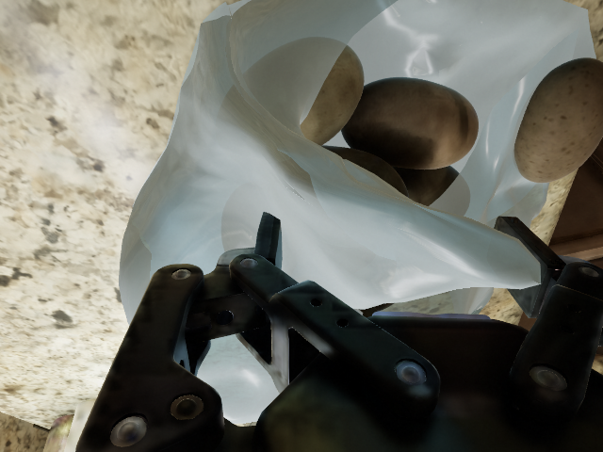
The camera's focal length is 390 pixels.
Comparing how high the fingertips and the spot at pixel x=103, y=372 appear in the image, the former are higher.
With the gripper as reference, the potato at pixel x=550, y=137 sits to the right.
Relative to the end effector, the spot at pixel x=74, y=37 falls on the left.
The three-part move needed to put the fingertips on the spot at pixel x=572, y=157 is 11 centimetres right, 1 centimetre up and 5 centimetres forward.
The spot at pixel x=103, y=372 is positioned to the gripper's left.
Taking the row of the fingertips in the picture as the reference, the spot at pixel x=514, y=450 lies below it.
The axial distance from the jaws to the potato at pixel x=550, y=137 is 5 centimetres.
